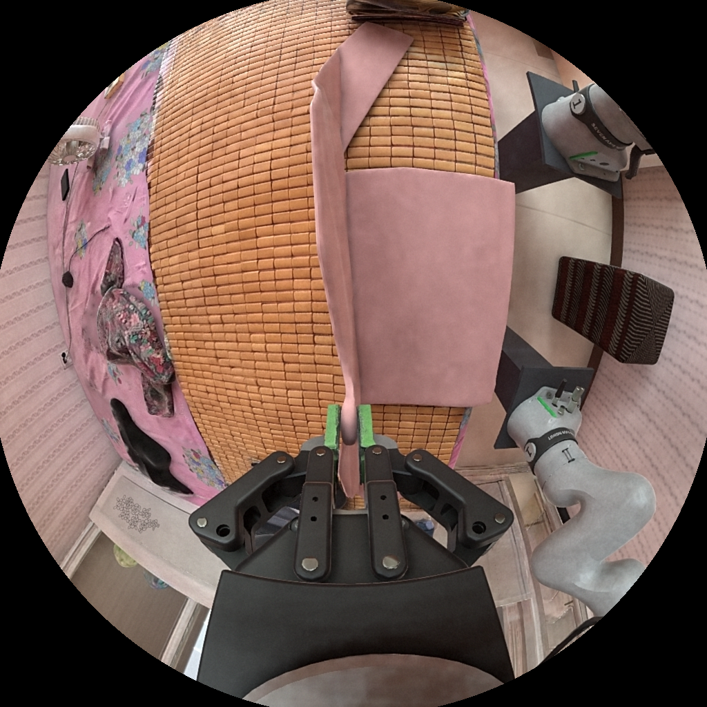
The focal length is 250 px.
The distance from the crumpled black garment at (144, 455) to the pink garment at (422, 334) is 124 centimeters.
The distance from the dark striped box at (622, 299) to the dark floral garment at (138, 349) is 140 centimeters.
The distance from the point at (489, 529) to the point at (299, 199) is 48 centimeters.
The distance from the point at (573, 453) to the point at (402, 414) is 37 centimeters.
The distance from the point at (340, 454) to the point at (404, 377) is 32 centimeters.
Looking through the camera, the crumpled black garment at (144, 455) is about 80 centimeters away.
